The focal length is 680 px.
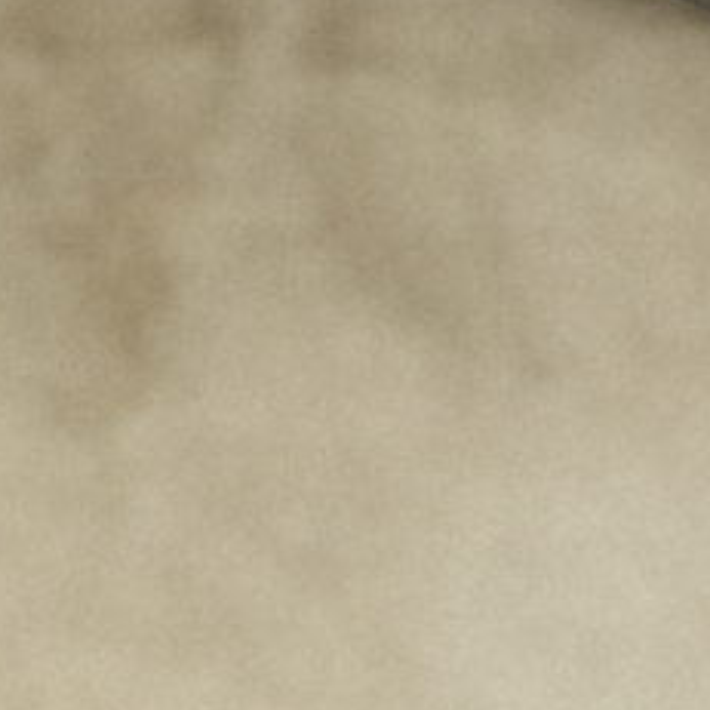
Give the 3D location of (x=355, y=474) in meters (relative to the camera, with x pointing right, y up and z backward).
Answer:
(0.000, -0.014, -0.078)

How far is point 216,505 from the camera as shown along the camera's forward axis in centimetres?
7.9

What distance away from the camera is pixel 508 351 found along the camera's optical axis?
7.8 centimetres

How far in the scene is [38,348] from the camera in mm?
84

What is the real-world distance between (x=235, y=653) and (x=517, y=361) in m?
0.049

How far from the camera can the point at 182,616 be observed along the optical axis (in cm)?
7.8

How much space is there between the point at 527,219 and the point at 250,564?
5.3 cm

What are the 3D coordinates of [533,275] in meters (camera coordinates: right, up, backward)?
(0.021, 0.010, -0.079)

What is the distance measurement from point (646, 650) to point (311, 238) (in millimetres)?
65

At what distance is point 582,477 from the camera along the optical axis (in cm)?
7.6

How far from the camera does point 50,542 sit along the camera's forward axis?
3.18 inches

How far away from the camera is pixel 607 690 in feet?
0.237

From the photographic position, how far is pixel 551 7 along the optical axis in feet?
0.273

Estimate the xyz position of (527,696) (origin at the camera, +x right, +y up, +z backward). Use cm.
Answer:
(2.1, -4.1, -7.3)

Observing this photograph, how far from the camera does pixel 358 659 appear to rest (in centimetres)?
7.6

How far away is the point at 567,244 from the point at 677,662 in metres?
0.054
